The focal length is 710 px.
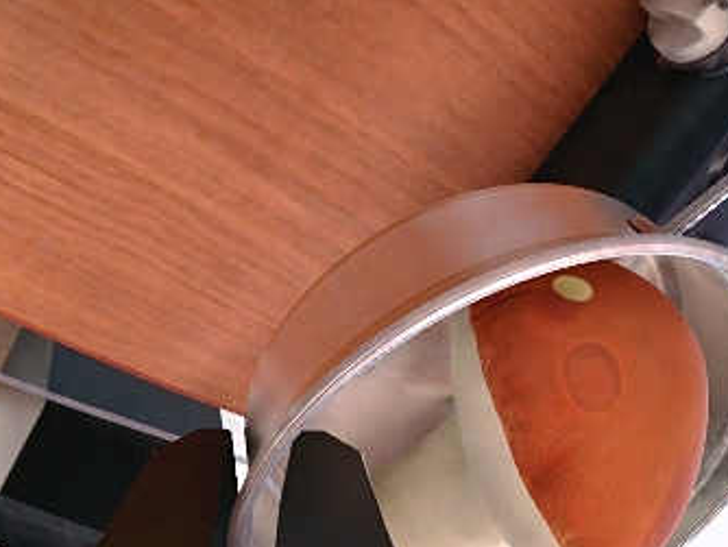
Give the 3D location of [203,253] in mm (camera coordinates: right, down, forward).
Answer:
(-46, -6, 200)

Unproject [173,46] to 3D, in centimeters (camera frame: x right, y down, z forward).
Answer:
(-4.7, -5.8, 16.9)

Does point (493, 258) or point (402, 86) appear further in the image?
point (402, 86)

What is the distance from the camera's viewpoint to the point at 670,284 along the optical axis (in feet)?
0.417

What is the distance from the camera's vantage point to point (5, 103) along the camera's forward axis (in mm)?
163

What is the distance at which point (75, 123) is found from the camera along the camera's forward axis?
0.562 feet

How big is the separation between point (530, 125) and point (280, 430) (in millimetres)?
154

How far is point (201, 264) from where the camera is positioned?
0.202 metres

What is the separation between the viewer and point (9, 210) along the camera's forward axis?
0.177 metres

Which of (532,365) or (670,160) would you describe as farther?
(670,160)

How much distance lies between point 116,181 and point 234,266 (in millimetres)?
43

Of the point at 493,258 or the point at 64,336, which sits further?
the point at 64,336

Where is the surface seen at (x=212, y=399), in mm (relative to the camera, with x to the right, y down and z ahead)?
(-49, 41, 227)

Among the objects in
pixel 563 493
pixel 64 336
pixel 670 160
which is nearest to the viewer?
pixel 563 493

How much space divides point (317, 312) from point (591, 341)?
0.038 m

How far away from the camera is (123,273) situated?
19.6cm

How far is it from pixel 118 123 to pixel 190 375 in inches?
3.35

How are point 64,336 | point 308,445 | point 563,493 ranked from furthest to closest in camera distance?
1. point 64,336
2. point 308,445
3. point 563,493

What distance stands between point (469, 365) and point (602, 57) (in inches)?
5.92

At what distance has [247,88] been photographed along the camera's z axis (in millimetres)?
180

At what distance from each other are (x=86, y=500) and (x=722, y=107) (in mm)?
516

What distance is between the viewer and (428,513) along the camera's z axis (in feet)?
0.384

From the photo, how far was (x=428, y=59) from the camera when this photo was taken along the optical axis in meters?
0.190
